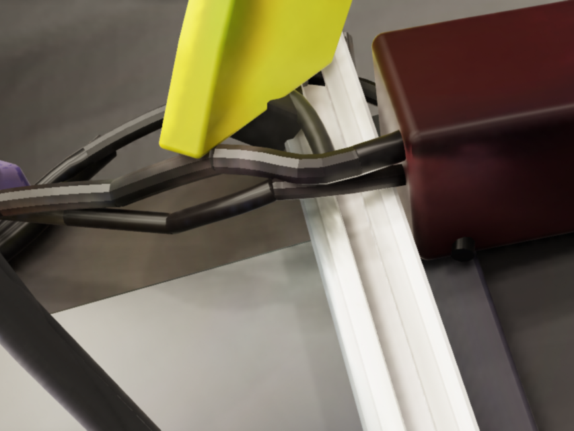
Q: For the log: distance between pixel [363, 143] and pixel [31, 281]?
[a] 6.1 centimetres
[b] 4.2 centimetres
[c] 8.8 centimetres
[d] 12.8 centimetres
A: [d]
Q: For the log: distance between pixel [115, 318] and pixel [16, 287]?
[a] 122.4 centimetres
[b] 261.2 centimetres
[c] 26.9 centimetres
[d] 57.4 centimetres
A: [c]
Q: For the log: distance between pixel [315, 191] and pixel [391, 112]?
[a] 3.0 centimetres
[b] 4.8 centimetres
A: [a]
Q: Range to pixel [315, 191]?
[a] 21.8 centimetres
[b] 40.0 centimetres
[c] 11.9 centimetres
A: [b]
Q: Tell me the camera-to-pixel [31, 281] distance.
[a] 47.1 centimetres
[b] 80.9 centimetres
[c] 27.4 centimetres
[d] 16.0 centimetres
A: [a]
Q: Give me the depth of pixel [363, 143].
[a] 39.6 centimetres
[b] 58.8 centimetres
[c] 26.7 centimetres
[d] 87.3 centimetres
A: [a]
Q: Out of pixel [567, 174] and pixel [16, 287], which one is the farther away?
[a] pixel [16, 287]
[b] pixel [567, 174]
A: [b]
